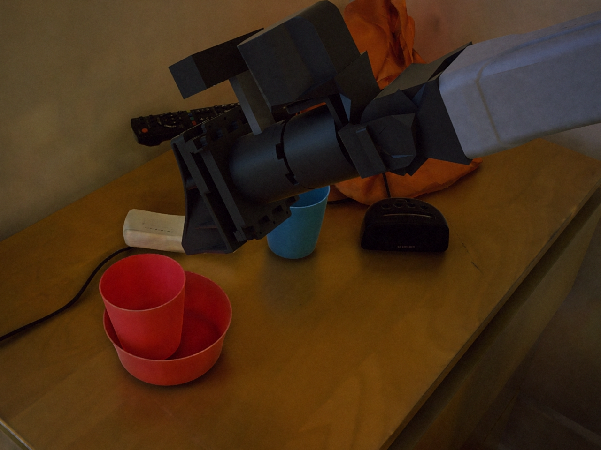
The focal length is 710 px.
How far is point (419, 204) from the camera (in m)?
0.835
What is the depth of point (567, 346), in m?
1.288
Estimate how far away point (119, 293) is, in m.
0.671
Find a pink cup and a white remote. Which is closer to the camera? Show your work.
Pink cup: at (149, 288), depth ≈ 68.8 cm
White remote: at (157, 240), depth ≈ 78.6 cm
Depths: 68.8 < 78.6
Closer to the camera: pink cup
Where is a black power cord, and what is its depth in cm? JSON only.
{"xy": [18, 331], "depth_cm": 69.3}
